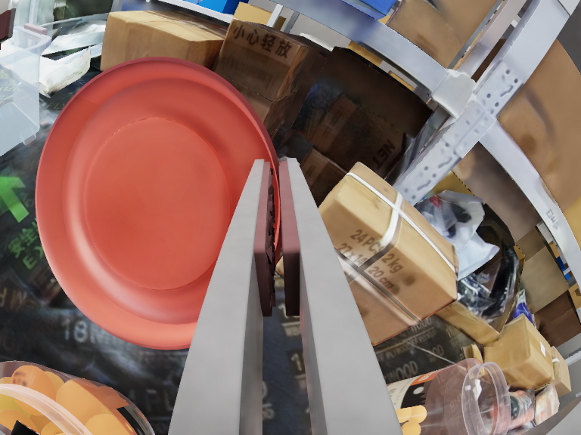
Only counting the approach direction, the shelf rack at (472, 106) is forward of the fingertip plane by 25.8 centimetres.
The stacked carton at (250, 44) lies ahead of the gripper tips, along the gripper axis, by 35.2 centimetres.
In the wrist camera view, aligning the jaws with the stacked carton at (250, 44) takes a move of 4.1 centimetres left and 11.4 centimetres up.
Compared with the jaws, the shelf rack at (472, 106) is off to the right.
